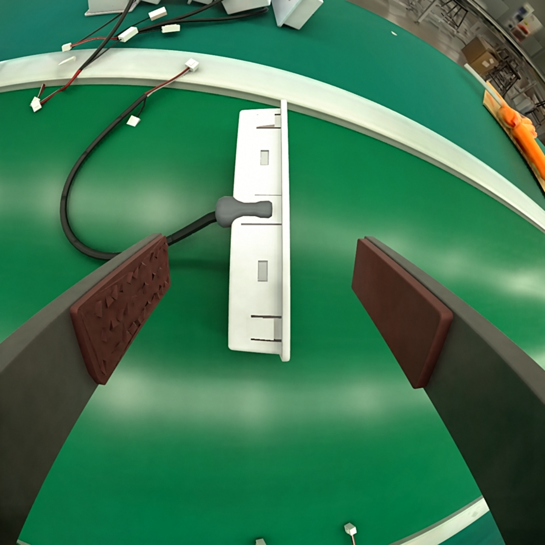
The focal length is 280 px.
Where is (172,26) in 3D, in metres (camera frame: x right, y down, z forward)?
(-0.096, -0.236, 0.181)

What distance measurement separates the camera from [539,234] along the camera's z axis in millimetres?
325

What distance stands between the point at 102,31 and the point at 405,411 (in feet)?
1.530

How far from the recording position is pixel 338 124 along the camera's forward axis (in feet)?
0.724

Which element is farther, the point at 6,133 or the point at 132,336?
the point at 6,133

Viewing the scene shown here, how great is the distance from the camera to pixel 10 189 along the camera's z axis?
137 mm

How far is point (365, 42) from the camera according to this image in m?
0.272

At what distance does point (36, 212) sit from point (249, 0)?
0.960 ft

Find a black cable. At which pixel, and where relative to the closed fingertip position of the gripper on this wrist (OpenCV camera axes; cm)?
(63, 210), offset (-13.4, -3.7, 4.8)

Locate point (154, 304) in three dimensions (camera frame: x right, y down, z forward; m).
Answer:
(-0.037, 0.010, 0.082)

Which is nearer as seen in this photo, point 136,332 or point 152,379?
point 136,332

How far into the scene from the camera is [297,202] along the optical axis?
195mm

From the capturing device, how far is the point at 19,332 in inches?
1.26

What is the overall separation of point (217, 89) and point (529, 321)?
0.473 metres

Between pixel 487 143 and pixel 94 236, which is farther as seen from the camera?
pixel 487 143

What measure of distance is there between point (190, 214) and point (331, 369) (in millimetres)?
140

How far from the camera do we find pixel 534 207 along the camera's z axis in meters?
0.319

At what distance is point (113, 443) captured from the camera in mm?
133
